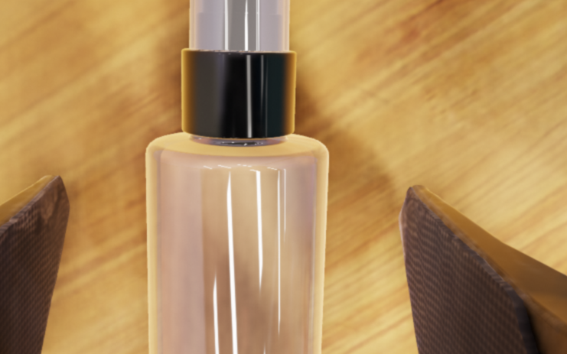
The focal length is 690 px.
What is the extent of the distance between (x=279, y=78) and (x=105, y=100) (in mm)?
47

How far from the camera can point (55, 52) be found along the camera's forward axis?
15.2 cm

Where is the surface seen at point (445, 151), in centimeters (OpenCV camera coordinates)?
(3.8, -0.6, 16.1)

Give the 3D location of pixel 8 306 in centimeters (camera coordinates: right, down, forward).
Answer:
(-4.6, 2.1, 11.5)

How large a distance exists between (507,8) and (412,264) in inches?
2.43

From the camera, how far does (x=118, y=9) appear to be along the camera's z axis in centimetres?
15.1

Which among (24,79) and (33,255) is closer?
(33,255)

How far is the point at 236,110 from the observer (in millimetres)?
127

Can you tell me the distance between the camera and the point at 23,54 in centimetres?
15.2

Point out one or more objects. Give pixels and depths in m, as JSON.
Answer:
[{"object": "beige foundation bottle", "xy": [201, 222], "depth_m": 0.125}]

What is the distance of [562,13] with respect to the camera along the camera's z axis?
156mm

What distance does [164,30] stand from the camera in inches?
6.01

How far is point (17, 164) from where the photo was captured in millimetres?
157

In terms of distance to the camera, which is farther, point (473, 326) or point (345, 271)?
point (345, 271)

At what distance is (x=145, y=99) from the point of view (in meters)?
0.16

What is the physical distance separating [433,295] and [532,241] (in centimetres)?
5.0

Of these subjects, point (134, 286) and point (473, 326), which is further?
point (134, 286)
